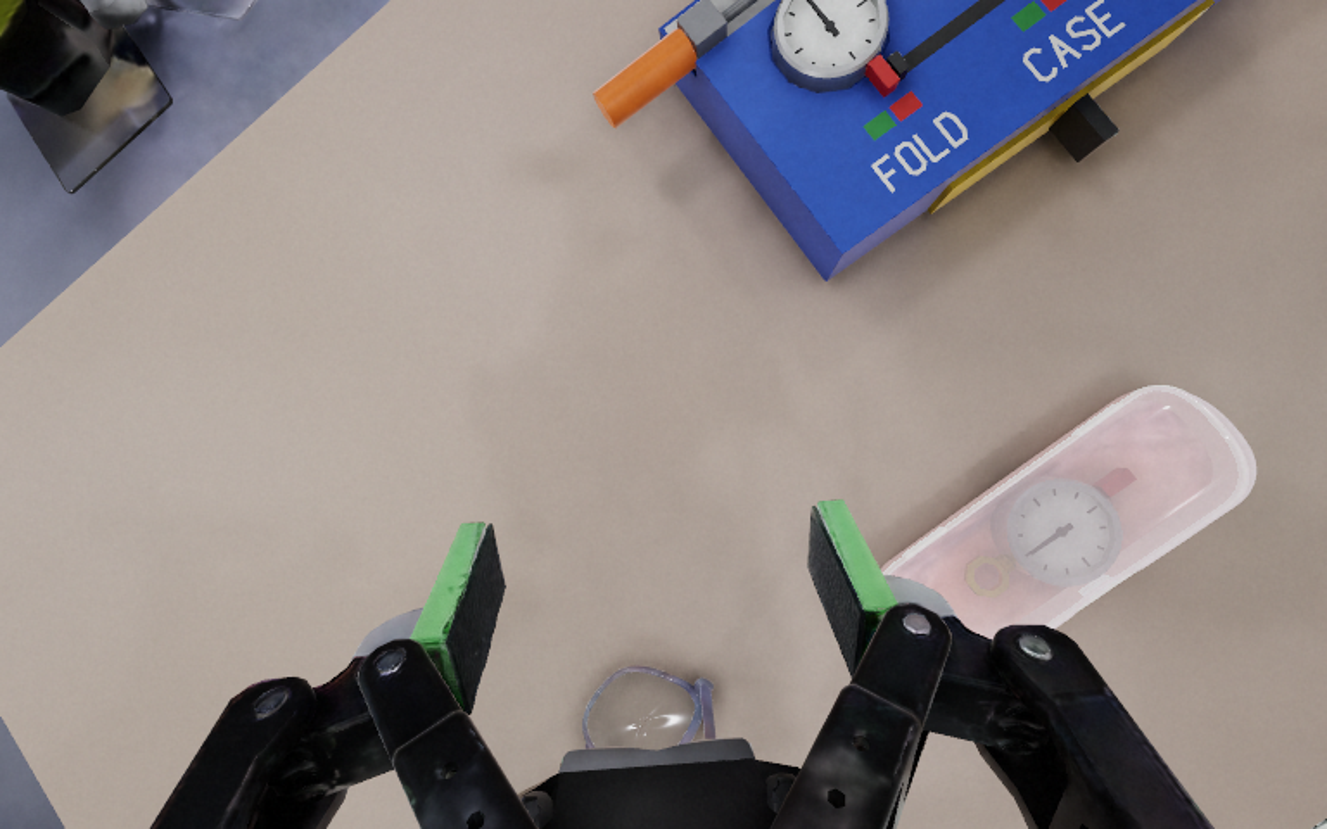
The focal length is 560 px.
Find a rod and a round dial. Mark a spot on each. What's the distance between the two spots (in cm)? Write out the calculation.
Rod: pixel (657, 73), depth ≈ 24.1 cm
Round dial: pixel (809, 56), depth ≈ 23.3 cm
Difference in the image plane ≈ 6.4 cm
Depth difference = 24.1 − 23.3 = 0.8 cm
Straight-line distance = √(difference in the image plane² + depth difference²) = √(6.4² + 0.8²) = 6.4 cm
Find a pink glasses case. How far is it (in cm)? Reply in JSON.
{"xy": [1172, 479], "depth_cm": 22.2}
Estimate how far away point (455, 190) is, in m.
0.303
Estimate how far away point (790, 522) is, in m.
0.275
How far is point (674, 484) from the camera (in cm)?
28.2
